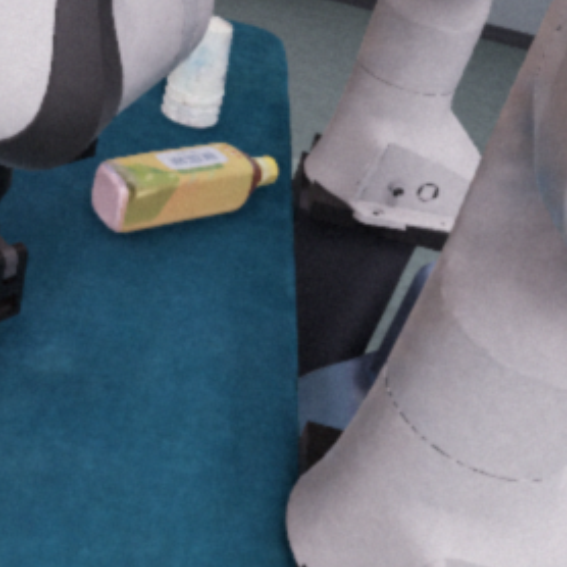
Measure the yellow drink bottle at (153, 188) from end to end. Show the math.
Actual span ≈ 18.3 cm
Edges: (92, 201), (261, 167)
Span in the image = √((261 − 92)² + (201 − 167)²) = 172 px
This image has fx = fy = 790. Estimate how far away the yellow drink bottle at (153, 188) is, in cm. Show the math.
Distance from the camera = focal length × actual span ÷ span in the image = 790 × 18.3 ÷ 172 = 84.1 cm
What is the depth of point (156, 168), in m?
0.757
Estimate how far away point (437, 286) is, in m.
0.397
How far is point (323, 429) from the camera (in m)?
0.589
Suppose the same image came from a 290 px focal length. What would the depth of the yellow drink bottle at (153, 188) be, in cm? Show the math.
Distance from the camera = focal length × actual span ÷ span in the image = 290 × 18.3 ÷ 172 = 30.9 cm
